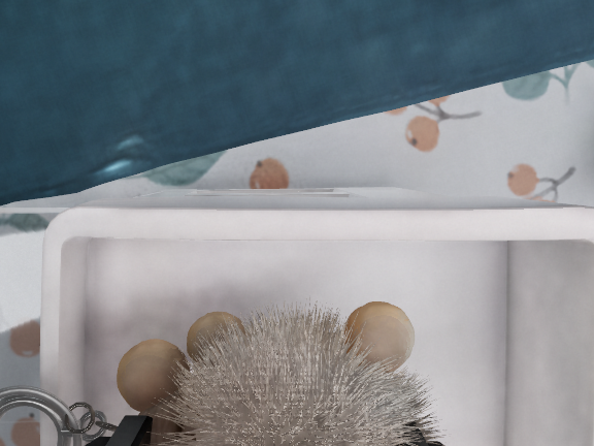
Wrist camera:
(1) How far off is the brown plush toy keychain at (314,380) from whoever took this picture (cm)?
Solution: 13.2 centimetres from the camera.
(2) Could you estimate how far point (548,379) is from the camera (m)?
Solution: 0.191 metres.
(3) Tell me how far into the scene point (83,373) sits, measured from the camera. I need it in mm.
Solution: It's roughly 210 millimetres from the lens.
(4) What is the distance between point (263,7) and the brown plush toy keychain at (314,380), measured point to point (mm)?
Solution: About 308 millimetres, straight-line.
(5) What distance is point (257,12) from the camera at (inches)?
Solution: Looks like 15.5 inches.
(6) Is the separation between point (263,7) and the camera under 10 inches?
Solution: no
